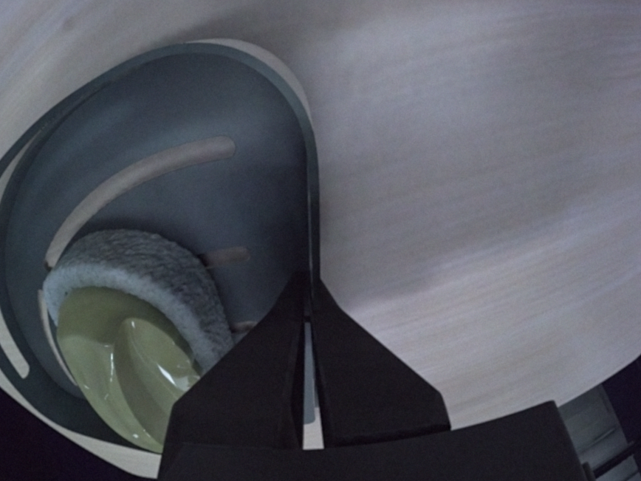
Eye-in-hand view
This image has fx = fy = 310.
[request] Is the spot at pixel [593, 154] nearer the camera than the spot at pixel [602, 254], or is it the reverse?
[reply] the spot at pixel [593, 154]
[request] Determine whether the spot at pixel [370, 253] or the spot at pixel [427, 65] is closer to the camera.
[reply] the spot at pixel [427, 65]
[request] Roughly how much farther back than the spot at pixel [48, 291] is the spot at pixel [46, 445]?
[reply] 56.1 cm
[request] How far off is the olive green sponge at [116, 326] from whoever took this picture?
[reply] 8.0 cm
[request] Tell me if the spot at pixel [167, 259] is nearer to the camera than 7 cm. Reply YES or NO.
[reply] NO
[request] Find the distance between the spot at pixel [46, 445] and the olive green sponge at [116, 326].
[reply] 131.6 cm
